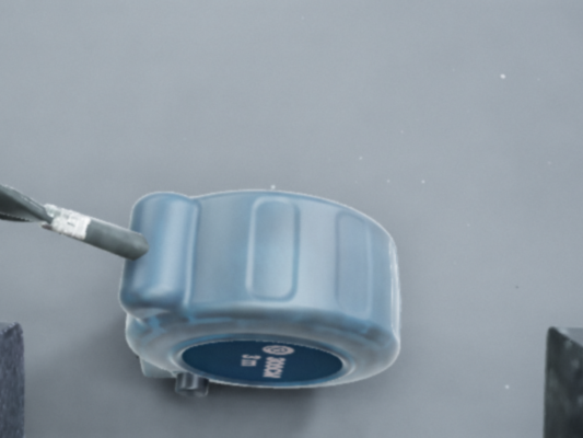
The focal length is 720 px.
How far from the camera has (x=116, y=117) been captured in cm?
22.3

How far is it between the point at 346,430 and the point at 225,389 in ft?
0.107

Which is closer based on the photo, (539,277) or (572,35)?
(539,277)

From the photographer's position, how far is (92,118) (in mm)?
222

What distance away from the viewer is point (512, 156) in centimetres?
22.3

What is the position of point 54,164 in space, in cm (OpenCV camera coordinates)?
(-7.1, -1.6, 21.4)

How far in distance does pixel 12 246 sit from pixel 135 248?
3.27 inches

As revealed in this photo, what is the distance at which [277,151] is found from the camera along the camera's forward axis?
22.0 centimetres

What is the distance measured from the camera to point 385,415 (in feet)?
0.612

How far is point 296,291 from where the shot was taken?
134mm

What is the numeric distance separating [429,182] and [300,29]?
69 mm

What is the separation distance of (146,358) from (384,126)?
0.108 metres

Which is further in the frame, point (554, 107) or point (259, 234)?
point (554, 107)

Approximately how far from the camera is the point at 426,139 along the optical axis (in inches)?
8.84

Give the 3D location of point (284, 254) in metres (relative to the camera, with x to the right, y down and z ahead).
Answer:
(-0.001, 0.007, 0.137)

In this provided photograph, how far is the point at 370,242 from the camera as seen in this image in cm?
14.8

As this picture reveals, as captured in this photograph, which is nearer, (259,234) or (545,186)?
(259,234)
